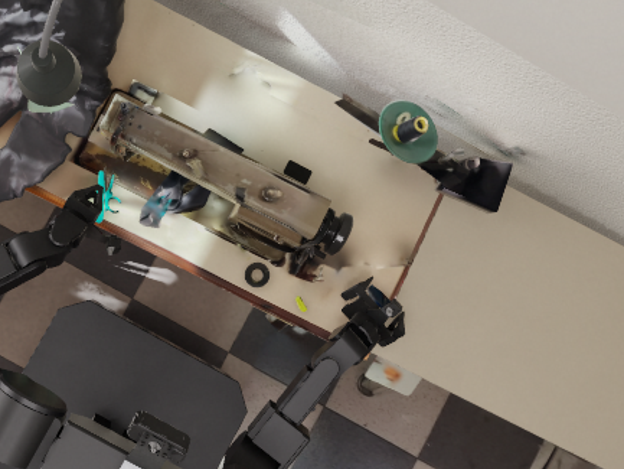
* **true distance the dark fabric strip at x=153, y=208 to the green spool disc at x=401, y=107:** 57 cm
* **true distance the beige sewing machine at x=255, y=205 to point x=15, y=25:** 61 cm
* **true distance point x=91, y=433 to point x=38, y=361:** 105 cm
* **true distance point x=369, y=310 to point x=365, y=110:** 43 cm
